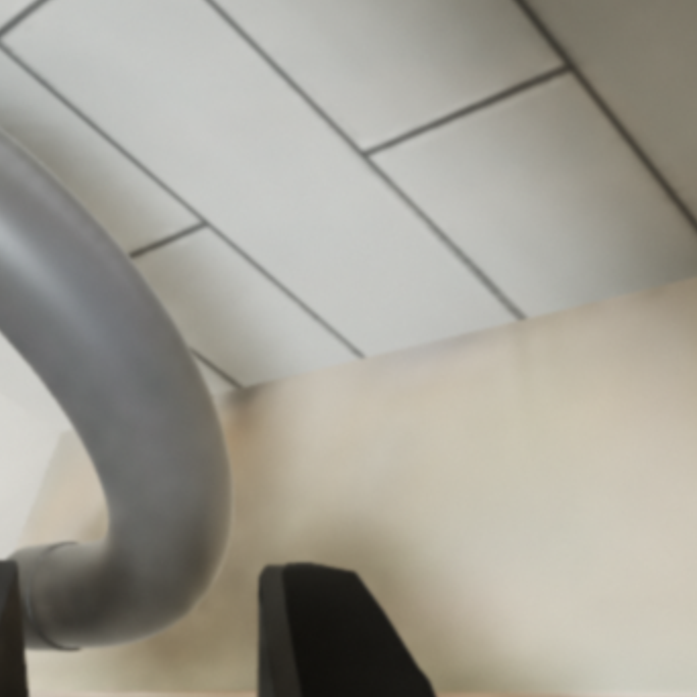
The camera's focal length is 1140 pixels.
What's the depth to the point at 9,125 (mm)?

199

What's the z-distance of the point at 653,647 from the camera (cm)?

16

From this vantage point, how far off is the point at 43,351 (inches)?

6

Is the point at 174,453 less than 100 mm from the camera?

No.

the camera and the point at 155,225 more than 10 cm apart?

Yes.

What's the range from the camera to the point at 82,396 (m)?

0.15

